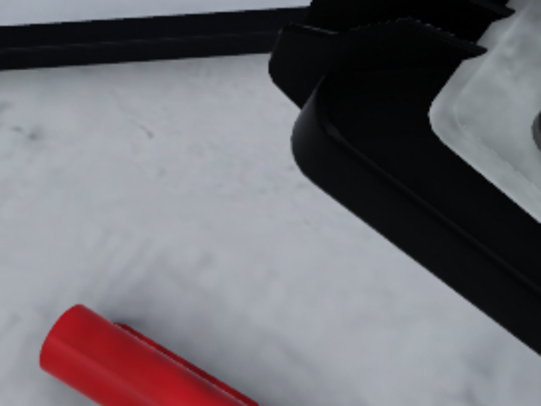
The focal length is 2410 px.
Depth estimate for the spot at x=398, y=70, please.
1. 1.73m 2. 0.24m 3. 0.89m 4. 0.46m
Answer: 2
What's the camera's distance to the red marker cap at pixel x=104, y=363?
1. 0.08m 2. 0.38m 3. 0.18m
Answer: 2
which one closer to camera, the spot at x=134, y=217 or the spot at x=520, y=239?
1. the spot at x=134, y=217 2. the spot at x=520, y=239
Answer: 2
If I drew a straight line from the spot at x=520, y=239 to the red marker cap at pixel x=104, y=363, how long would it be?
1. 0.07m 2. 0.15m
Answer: 2
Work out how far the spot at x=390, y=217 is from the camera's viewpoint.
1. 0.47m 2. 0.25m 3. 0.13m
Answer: 2
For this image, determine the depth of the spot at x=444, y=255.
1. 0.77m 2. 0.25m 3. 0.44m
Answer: 2
